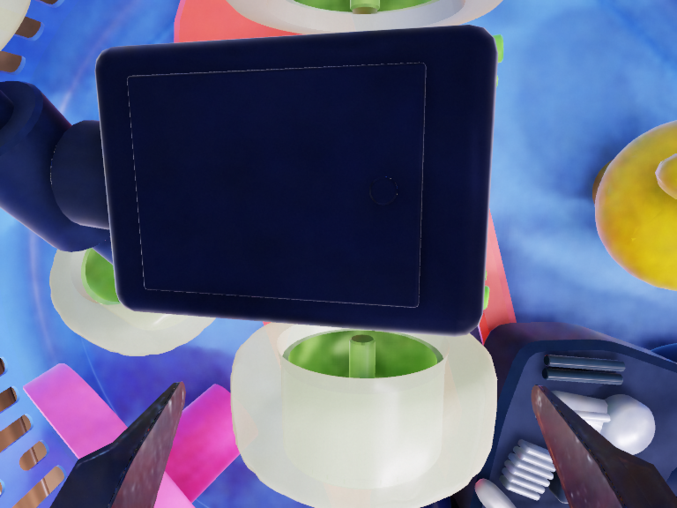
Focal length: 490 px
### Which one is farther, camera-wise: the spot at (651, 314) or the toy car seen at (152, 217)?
the spot at (651, 314)

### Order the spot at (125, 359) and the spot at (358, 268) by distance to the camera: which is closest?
The closer one is the spot at (358, 268).

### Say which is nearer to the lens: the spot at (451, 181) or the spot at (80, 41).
The spot at (451, 181).

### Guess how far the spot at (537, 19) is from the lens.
Roughly 19.5 centimetres.

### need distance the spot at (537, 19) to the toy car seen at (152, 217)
It's about 16.9 centimetres.

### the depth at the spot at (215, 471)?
It's 22.4 centimetres away.

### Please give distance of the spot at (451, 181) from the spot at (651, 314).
About 17.4 centimetres, straight-line.

